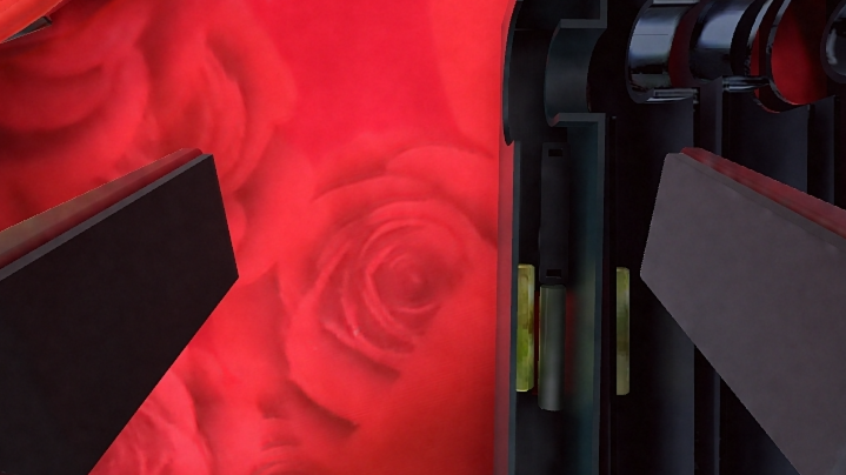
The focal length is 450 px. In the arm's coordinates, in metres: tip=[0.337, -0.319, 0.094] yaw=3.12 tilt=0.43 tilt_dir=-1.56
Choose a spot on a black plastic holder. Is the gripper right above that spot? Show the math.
Black plastic holder: pixel (541, 42)
Where the gripper would land: (441, 221)
Gap right in the image ≈ 0.031 m
Gap up in the image ≈ 0.055 m
Image right, in the arm's axes = (cos(yaw), sin(yaw)) = (cos(3.12), sin(3.12)) = (-1.000, 0.022)
Image up, in the arm's axes = (-sin(yaw), cos(yaw)) = (-0.022, -1.000)
Move = gap right × image right + gap up × image up = 0.031 × (-1.000, 0.022) + 0.055 × (-0.022, -1.000) = (-0.032, -0.054) m
Target = tip + move = (0.337, -0.319) + (-0.032, -0.054) = (0.305, -0.373) m
Length of the move = √((-0.032)² + (-0.054)²) = 0.063 m
Lined up (within 0.02 m)? 0.063 ≥ 0.02, so no
